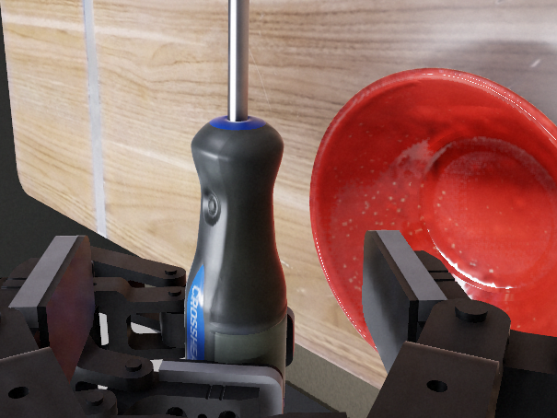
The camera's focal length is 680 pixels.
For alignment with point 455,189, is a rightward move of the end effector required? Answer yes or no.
yes
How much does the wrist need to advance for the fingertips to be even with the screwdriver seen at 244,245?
roughly 4.7 centimeters
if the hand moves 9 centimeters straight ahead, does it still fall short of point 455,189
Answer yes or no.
yes
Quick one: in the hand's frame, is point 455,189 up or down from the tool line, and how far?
4.9 centimeters down
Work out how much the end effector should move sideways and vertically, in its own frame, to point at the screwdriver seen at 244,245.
0.5 centimeters right, 1.2 centimeters down
